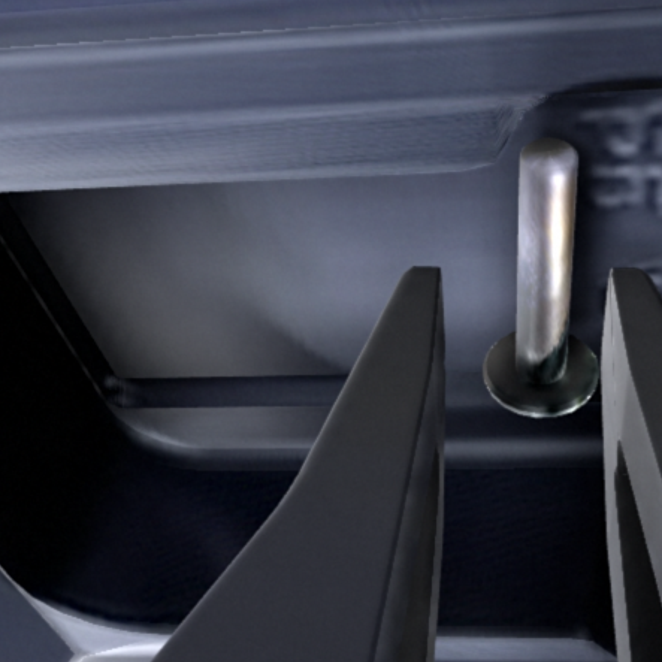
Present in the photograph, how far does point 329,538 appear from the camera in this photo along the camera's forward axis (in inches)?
3.04

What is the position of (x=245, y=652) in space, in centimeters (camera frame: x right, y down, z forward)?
(-0.4, 1.7, 7.0)

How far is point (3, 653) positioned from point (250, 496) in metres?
0.033

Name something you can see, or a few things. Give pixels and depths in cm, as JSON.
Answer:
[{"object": "bolt", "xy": [550, 372], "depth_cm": 12.8}]

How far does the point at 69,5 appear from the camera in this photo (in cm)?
7.3

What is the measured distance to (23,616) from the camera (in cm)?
15.2

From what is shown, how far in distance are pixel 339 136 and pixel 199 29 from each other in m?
0.015

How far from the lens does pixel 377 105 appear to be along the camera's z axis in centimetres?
8.1

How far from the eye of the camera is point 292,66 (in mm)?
76

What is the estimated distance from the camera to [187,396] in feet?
0.511

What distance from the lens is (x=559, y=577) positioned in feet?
0.465

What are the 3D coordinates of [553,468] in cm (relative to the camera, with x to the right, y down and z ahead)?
(2.7, 1.7, 14.9)

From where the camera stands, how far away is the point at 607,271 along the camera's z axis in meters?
0.127

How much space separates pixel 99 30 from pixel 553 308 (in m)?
0.062
